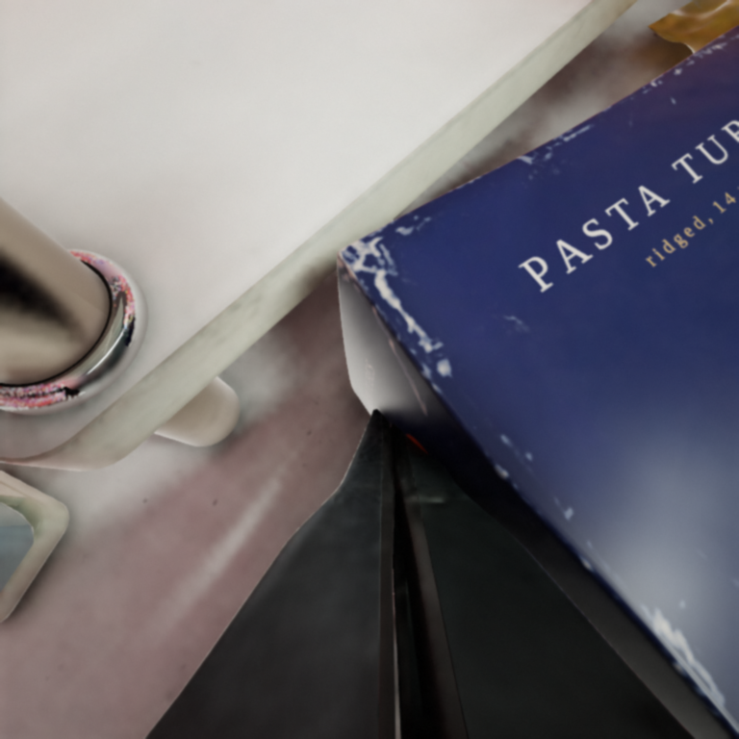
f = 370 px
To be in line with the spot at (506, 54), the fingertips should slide 0.030 m right.
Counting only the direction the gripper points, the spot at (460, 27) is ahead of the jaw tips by 0.064 m.
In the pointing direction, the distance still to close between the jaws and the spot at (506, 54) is 0.055 m.
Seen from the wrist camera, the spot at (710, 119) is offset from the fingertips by 0.071 m right.
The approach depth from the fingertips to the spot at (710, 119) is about 0.031 m.
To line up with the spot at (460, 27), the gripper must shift right.
